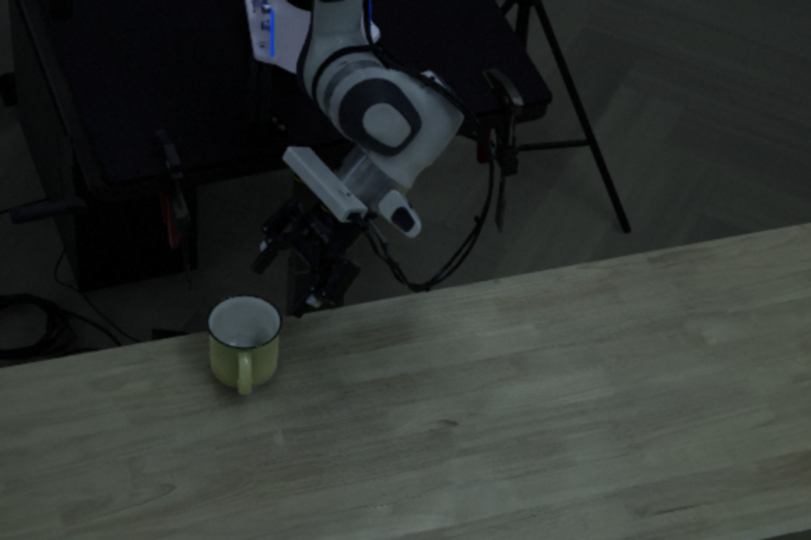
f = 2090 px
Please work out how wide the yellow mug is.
roughly 0.09m

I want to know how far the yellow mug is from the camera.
roughly 2.72m

